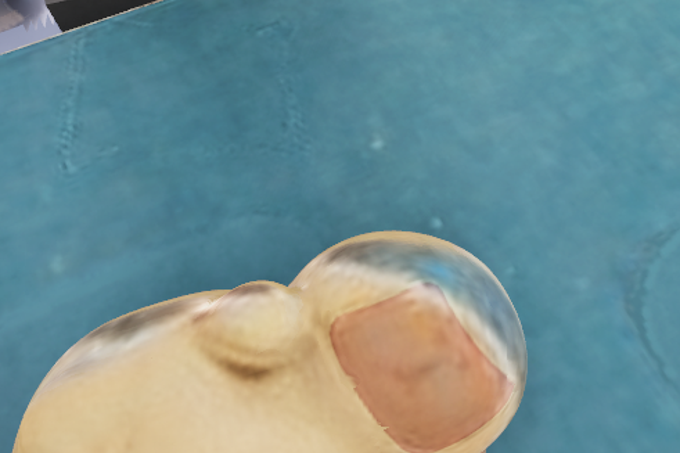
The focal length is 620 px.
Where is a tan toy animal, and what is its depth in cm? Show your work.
Location: (292, 387)
Opposite edges: (21, 422), (509, 422)
Size in the image = 509 − 21 = 488 px
True size ≈ 17.4 cm
Depth = focal length × true size ÷ size in the image = 620 × 17.4 ÷ 488 = 22.1 cm
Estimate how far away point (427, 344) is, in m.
0.212
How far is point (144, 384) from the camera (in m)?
0.216
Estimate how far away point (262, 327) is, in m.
0.220
